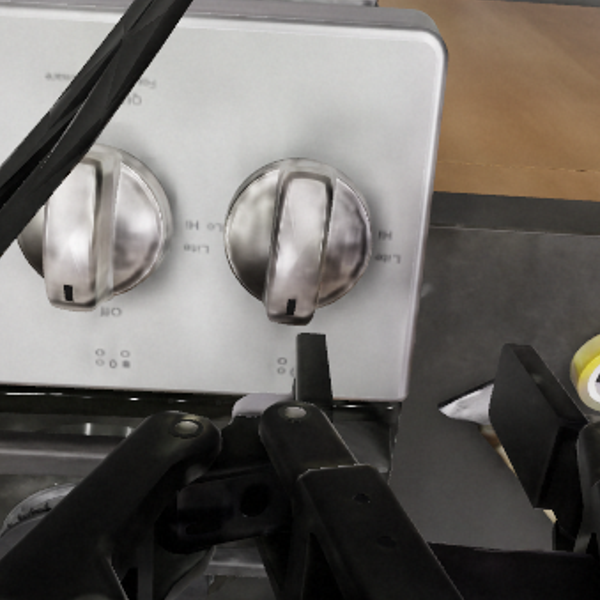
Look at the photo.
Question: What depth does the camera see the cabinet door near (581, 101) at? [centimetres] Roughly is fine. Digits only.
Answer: 58

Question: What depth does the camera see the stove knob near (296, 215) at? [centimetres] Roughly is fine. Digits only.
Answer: 21

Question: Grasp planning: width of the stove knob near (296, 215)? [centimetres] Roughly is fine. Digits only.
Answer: 5

